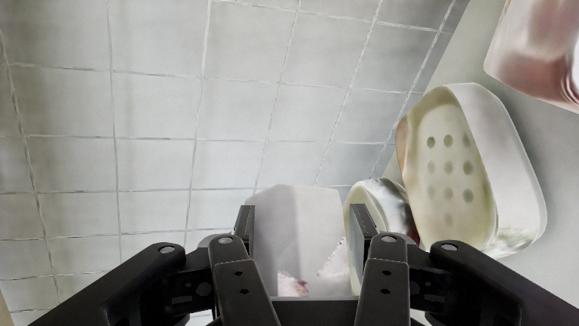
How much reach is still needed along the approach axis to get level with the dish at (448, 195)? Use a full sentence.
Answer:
Depth-wise, along the approach, the dish at (448, 195) lies in front of the fingers by 106 mm.
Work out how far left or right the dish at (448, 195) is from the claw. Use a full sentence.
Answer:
To line the gripper up with the dish at (448, 195), it needs to move 109 mm to the right.
